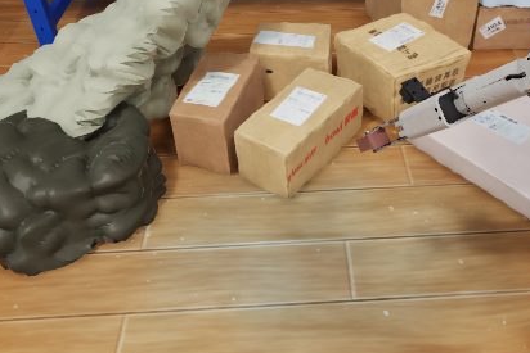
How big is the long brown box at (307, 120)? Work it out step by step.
Actual span ≈ 33.8 cm
Endpoints: (246, 179), (351, 79)
Apparent span = √((351 − 246)² + (179 − 79)²) = 145 px
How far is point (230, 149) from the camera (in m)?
1.247
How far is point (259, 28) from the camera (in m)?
1.501
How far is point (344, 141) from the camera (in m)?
1.343
